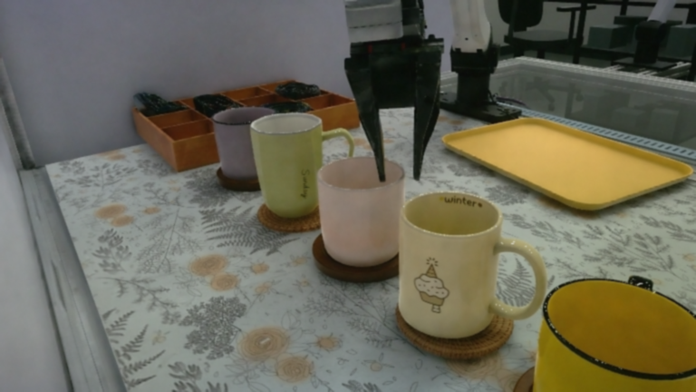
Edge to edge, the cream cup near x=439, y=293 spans 11 centimeters.
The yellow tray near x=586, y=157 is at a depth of 77 centimeters.
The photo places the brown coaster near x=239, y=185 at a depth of 71 centimeters.
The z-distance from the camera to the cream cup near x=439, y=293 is 40 centimeters.
